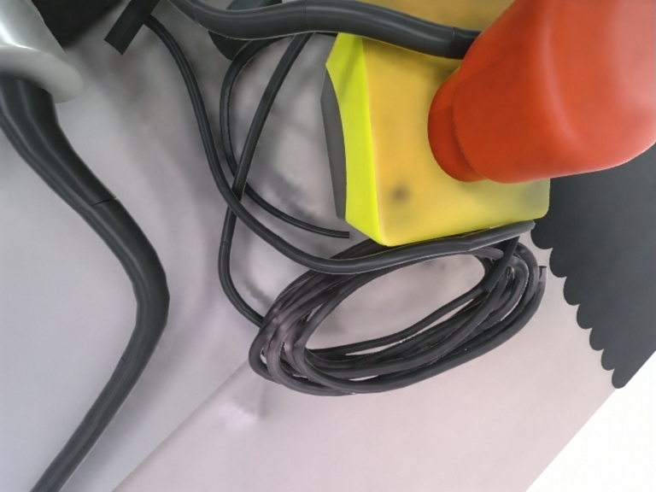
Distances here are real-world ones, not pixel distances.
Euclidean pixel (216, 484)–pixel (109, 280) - 0.16 m.
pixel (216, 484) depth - 0.14 m.
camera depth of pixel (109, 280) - 0.10 m.
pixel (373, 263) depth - 0.06 m.
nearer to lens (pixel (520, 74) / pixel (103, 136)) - Pixel (520, 74).
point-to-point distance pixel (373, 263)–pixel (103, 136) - 0.13 m.
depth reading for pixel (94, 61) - 0.08 m.
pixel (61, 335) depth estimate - 0.10 m.
